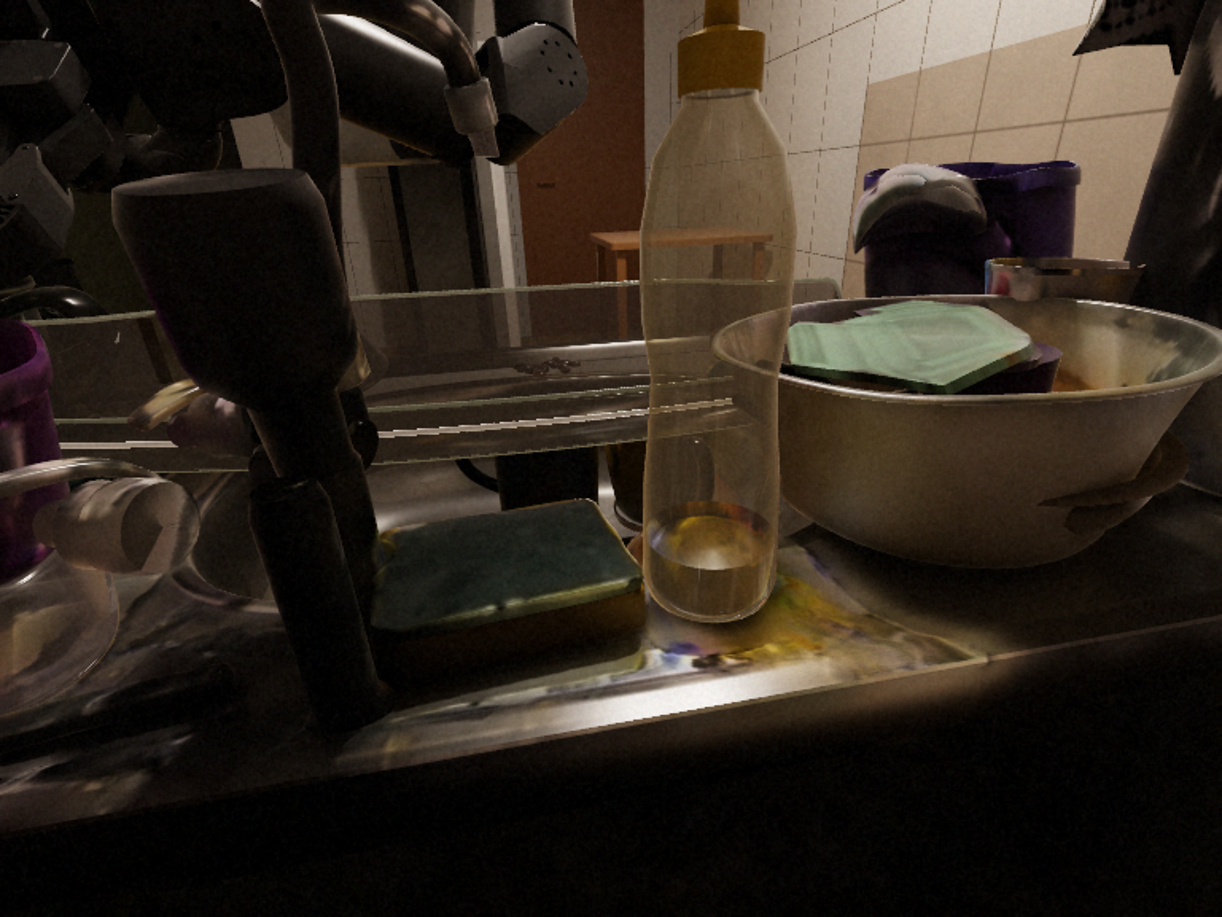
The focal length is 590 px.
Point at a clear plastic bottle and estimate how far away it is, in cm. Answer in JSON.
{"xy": [716, 354], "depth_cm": 20.7}
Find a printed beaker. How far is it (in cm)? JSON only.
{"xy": [1085, 285], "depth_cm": 35.6}
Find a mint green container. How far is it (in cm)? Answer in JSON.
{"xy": [923, 336], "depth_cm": 30.7}
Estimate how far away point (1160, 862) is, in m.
0.61
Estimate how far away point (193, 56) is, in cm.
37.0
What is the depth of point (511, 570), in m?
0.25
